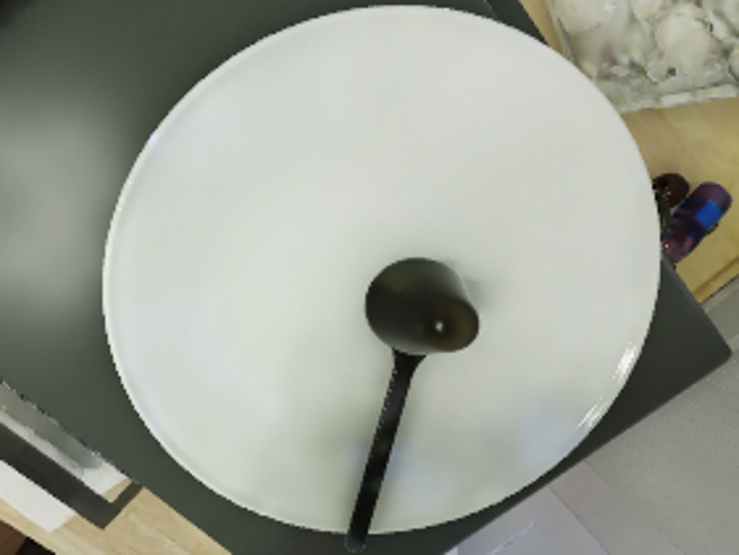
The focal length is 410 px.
Between the white plate @ (548, 195) and the spot at pixel (174, 203), what's closest to the camera?
Answer: the spot at pixel (174, 203)
Is it the spot at pixel (474, 98) or the spot at pixel (635, 96) that's farther from the camera?
Answer: the spot at pixel (635, 96)
Please give distance of the white plate @ (548, 195) from the black utensil @ (401, 301). (in cm)
Answer: 5.8cm
Which is nearer in depth, the spot at pixel (661, 30) or the spot at pixel (380, 203)?
Answer: the spot at pixel (380, 203)
How far is the spot at pixel (395, 240) from the spot at pixel (174, 203)? (in cm)
Answer: 7.4cm
